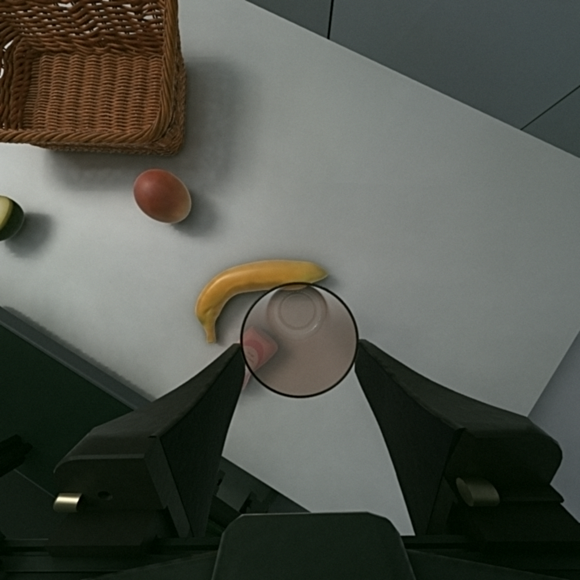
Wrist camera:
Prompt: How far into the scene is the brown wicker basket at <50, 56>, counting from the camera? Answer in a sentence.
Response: The scene depth at the brown wicker basket at <50, 56> is 275 mm.

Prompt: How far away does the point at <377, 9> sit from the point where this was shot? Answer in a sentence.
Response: The distance from the camera to the point at <377, 9> is 316 mm.

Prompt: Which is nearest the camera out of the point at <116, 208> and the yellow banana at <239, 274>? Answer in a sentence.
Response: Comparing how far the point at <116, 208> and the yellow banana at <239, 274> are from the camera, the nearer is the yellow banana at <239, 274>.

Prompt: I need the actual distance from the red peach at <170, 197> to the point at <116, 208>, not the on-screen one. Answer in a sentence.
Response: The vector from the red peach at <170, 197> to the point at <116, 208> has a length of 130 mm.

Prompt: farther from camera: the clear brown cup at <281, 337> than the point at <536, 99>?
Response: no

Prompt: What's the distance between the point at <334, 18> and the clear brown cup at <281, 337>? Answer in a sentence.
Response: The 3D distance between the point at <334, 18> and the clear brown cup at <281, 337> comes to 593 mm.

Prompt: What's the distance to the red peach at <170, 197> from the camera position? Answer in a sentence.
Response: Judging by eye, the red peach at <170, 197> is 233 mm from the camera.

